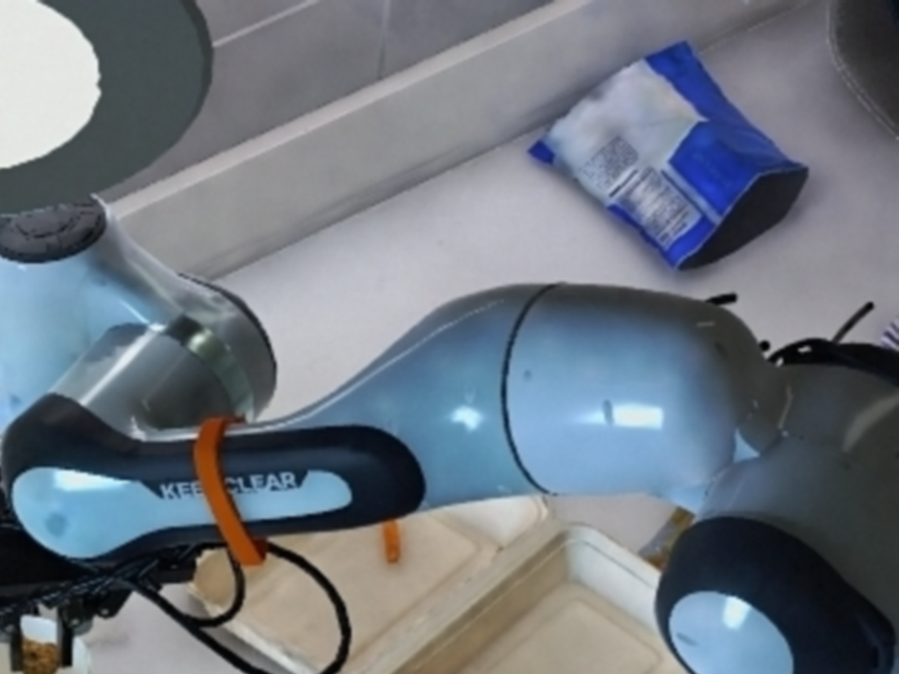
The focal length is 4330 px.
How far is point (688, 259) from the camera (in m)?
3.138
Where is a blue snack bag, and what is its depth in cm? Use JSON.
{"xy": [636, 135], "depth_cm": 317.6}
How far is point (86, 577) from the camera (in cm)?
235.6
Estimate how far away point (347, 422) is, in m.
2.238
